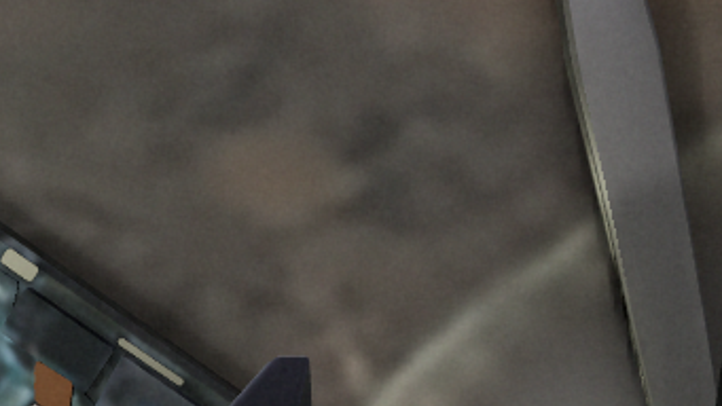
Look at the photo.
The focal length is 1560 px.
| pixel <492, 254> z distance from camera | 0.176 metres |
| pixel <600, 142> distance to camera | 0.167 metres |
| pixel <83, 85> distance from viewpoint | 0.177 metres |
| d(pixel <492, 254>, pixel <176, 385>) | 0.038 metres |
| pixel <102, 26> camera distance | 0.176 metres |
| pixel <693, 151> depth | 0.174 metres |
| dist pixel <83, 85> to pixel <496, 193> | 0.048 metres |
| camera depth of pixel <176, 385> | 0.175 metres |
